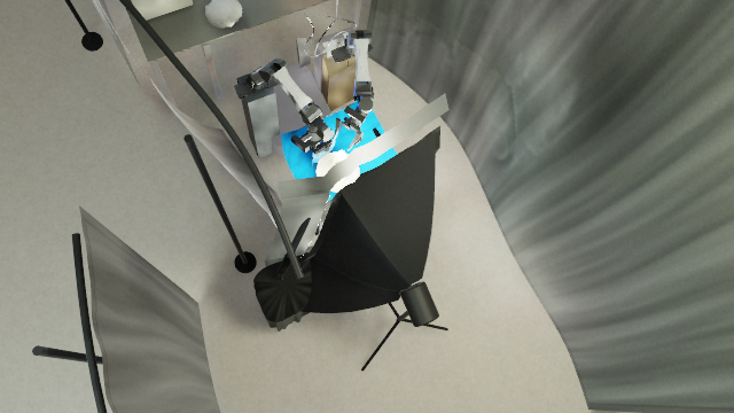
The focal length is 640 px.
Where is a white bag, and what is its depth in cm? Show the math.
Position in the image: (225, 13)
Opposite edges: (205, 13), (241, 13)
Span in pixels = 241 - 205 = 36 px
Actual span ≈ 17.6 cm
Depth = focal length × actual span / span in pixels = 640 × 17.6 / 36 = 312.9 cm
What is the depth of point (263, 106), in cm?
310.7
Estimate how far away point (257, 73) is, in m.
2.795
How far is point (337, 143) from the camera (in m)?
2.986
